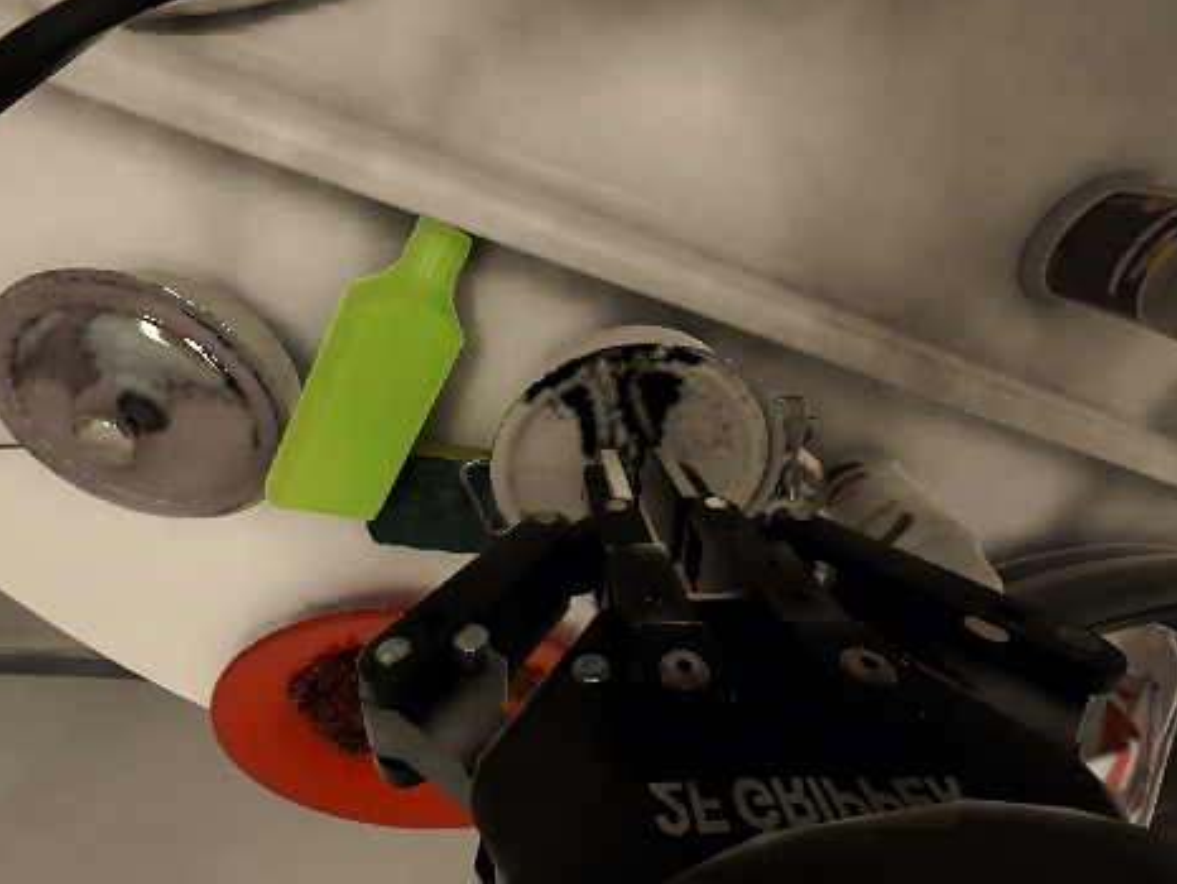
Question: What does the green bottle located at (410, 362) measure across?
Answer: approx. 1.6 inches

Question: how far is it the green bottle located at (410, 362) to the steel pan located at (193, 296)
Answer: approx. 2.9 inches

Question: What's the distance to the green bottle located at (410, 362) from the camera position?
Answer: approx. 6.6 inches

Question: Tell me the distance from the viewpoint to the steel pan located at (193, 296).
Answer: approx. 6.4 inches

